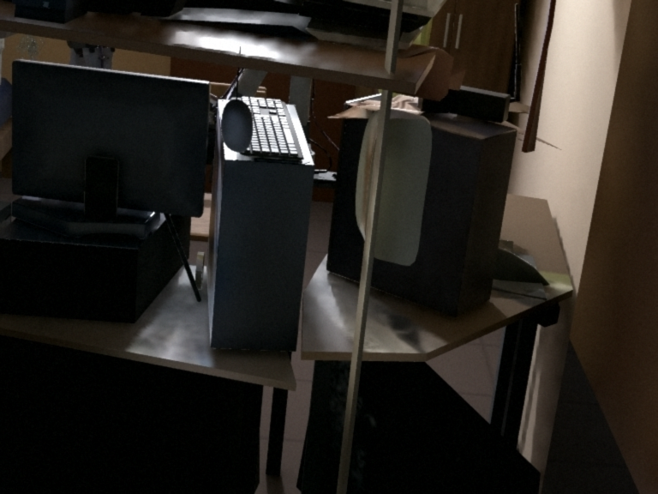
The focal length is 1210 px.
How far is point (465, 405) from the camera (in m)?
2.815
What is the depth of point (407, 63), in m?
2.316
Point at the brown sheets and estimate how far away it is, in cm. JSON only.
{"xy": [367, 108], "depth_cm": 266.4}
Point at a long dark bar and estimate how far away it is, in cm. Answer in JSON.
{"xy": [170, 224], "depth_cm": 279.0}
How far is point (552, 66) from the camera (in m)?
4.152
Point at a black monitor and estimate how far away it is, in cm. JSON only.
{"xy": [124, 157], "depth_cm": 262.4}
